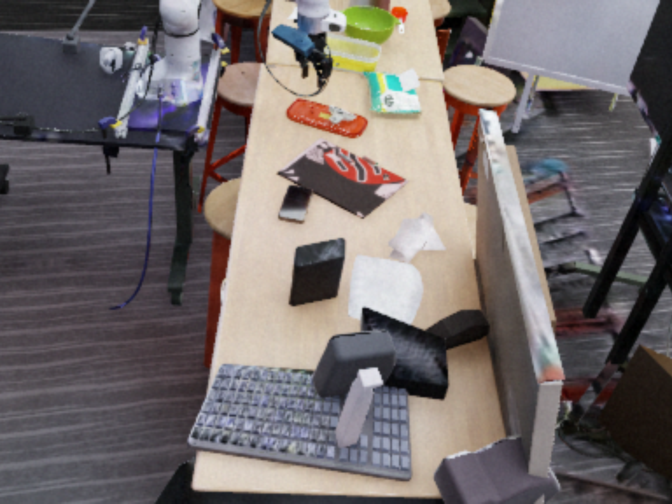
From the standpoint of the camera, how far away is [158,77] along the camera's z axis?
8.318 feet

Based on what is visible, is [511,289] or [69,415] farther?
[69,415]

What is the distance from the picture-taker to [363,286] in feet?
5.865

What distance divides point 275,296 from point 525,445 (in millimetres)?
676

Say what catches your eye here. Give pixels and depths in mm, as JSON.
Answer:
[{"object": "green wipes package", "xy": [387, 93], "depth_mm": 2346}, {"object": "red food tub lid", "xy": [296, 114], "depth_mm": 2272}, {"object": "keyboard", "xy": [284, 420], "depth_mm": 1472}, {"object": "upright rectangular slab", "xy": [536, 401], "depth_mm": 1168}, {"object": "black box", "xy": [322, 263], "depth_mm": 1647}]

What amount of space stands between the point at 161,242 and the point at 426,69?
52.98 inches

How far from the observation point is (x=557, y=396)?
115.3 centimetres

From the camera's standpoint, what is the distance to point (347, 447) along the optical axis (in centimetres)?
144.8

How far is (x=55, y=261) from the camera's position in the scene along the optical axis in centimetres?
309.3

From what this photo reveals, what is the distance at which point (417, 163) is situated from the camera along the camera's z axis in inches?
85.66

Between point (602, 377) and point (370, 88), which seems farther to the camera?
point (602, 377)

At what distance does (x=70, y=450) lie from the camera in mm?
2478

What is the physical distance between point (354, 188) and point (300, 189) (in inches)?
5.82

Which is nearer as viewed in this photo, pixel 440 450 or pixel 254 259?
pixel 440 450

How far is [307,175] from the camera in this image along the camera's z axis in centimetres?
206.9

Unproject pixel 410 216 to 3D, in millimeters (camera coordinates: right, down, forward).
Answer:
(194, -94, 1998)

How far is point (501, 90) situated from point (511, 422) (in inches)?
78.92

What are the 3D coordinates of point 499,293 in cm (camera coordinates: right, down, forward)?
(32.8, 8.2, 152.6)
